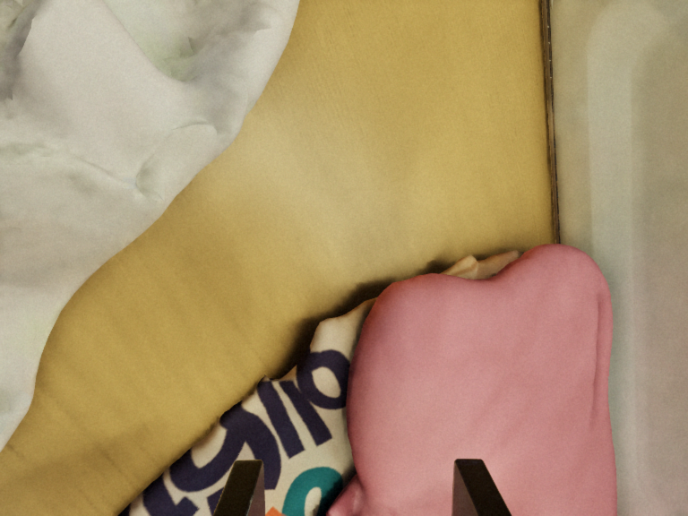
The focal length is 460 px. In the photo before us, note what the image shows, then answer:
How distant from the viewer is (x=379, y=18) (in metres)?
0.194

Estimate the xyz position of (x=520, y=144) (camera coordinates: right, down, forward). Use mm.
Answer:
(99, -64, 256)

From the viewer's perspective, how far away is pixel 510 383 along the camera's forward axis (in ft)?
0.673

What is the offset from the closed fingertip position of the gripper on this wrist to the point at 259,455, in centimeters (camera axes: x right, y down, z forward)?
(-3.7, 1.8, 6.0)

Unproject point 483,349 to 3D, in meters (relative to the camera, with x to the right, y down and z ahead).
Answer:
(0.059, 0.039, 0.192)

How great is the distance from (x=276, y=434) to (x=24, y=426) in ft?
0.276

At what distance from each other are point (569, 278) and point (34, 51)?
0.733ft

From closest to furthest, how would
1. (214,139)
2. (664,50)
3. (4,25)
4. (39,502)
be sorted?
(4,25) < (214,139) < (39,502) < (664,50)

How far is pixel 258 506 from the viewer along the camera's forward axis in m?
0.105

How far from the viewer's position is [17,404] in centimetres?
12.6

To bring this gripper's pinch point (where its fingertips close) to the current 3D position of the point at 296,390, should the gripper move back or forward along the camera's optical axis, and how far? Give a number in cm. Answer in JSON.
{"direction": "forward", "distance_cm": 5.7}

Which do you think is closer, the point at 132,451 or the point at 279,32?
the point at 279,32

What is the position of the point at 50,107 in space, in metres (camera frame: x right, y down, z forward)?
(-0.061, -0.031, 0.094)

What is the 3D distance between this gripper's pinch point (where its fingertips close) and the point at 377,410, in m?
0.052

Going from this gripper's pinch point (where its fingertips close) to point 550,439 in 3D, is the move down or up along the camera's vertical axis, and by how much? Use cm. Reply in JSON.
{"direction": "down", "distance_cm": 3.3}

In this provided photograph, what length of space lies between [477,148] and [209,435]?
0.184 m

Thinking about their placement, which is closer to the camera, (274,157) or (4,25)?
(4,25)

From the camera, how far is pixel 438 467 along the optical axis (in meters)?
0.184

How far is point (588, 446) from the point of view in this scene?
0.254 metres

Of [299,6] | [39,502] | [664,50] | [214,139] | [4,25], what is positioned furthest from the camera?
[664,50]

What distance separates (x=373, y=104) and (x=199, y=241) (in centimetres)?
9.5

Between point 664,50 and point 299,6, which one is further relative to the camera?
point 664,50

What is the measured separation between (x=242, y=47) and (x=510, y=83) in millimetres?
180

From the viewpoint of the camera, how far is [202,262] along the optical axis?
0.537 ft

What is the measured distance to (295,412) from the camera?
0.183 m

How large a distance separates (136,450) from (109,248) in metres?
0.078

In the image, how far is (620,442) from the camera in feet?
0.930
